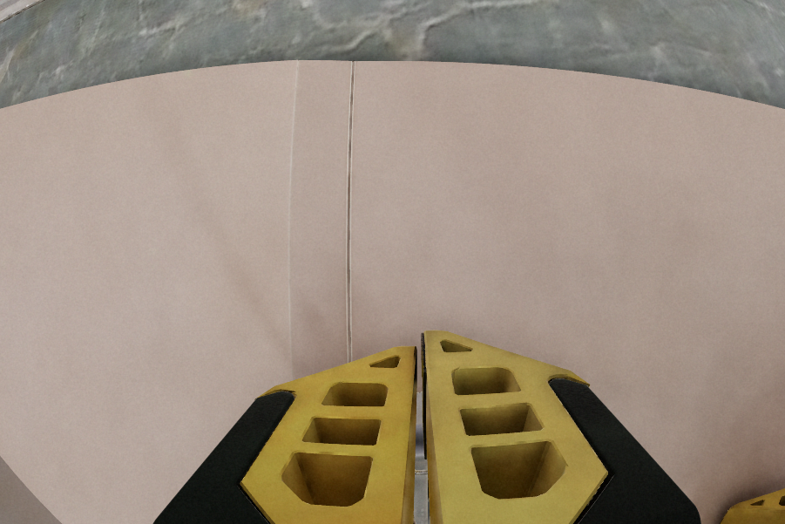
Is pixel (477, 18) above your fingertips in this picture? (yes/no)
Yes

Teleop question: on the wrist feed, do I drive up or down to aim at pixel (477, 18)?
Up

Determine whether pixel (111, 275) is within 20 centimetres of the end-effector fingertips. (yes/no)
Yes

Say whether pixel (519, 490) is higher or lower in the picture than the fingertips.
Lower

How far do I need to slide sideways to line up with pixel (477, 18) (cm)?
2.5 centimetres right

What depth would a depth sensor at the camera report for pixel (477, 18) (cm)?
About 14.9 centimetres

